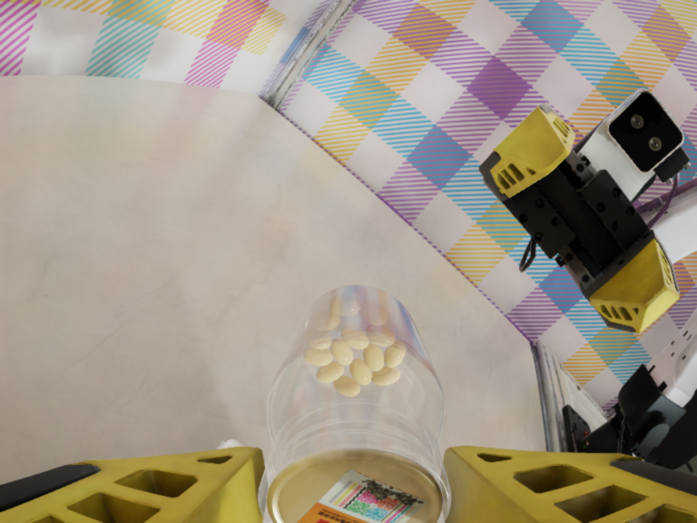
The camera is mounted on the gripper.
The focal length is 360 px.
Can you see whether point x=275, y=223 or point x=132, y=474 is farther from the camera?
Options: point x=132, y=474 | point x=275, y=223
point x=275, y=223
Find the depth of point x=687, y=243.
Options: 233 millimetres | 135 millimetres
233 millimetres
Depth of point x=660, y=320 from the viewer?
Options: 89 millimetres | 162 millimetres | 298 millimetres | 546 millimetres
546 millimetres
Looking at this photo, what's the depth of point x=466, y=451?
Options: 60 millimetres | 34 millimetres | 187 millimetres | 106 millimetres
60 millimetres
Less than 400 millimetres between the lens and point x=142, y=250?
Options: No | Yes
Yes
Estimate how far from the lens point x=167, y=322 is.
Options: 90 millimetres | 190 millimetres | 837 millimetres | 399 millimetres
190 millimetres
